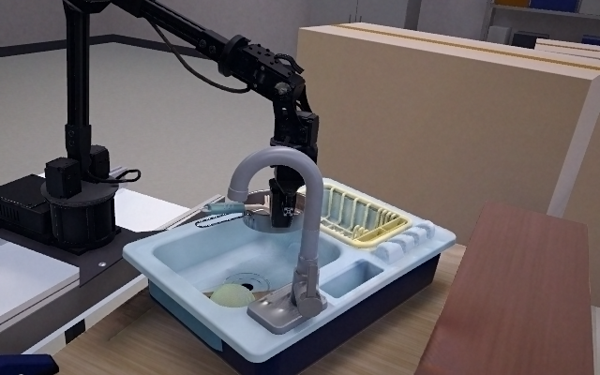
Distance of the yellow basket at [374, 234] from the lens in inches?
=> 29.9 inches
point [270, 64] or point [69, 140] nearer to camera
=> Point [270, 64]
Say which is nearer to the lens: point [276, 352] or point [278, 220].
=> Point [276, 352]
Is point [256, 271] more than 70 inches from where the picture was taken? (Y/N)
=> N
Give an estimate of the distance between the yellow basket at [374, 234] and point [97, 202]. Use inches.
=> 15.5 inches
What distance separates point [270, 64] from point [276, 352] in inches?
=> 12.1 inches
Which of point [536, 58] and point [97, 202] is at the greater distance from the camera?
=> Point [536, 58]
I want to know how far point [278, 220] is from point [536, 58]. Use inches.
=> 39.2 inches
